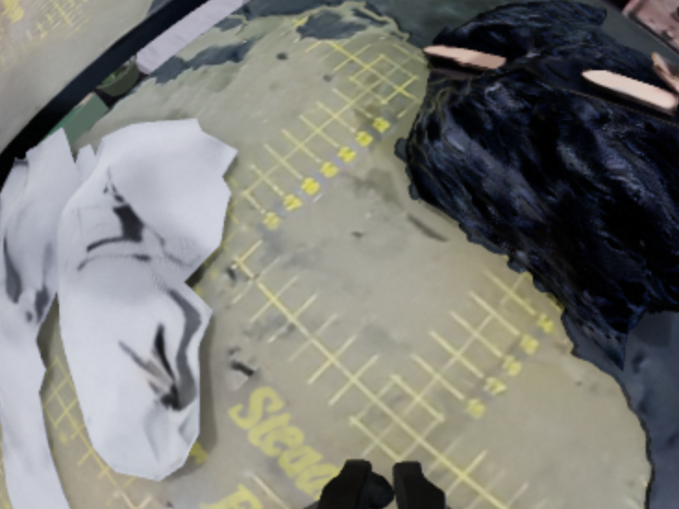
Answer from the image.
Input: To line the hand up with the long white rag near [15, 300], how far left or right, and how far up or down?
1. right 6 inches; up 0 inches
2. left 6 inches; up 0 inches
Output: 2.
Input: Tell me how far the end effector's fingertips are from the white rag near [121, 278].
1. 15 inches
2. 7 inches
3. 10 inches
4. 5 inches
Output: 4.
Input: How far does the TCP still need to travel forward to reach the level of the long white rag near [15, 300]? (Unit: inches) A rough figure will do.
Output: 2 inches
